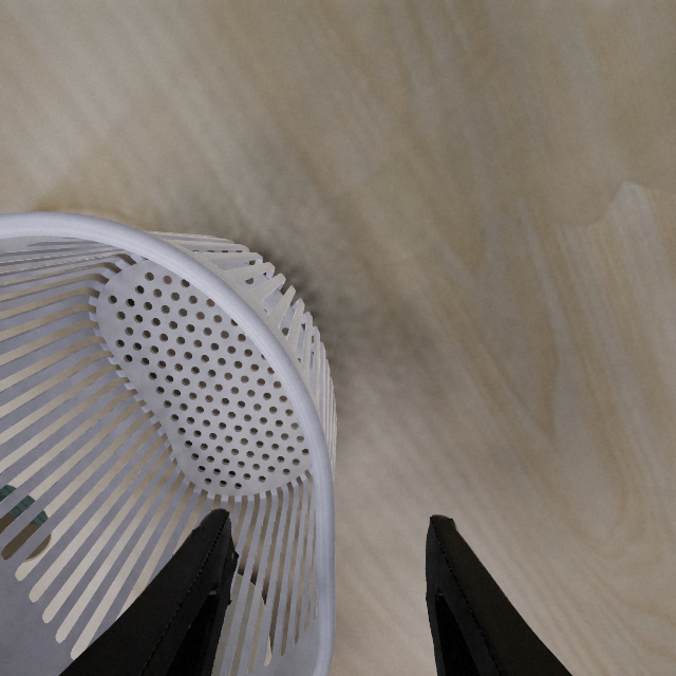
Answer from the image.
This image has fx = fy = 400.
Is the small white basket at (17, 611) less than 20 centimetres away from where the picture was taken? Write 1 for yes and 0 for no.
1
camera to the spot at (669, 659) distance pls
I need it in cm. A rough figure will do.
23 centimetres or so.
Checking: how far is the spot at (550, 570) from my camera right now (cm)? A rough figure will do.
Depth: 21 centimetres.
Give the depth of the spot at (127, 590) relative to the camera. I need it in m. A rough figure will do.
Maybe 0.14 metres.
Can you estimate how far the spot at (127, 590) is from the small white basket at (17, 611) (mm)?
Around 39 millimetres.
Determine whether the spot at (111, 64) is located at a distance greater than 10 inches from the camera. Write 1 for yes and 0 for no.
0
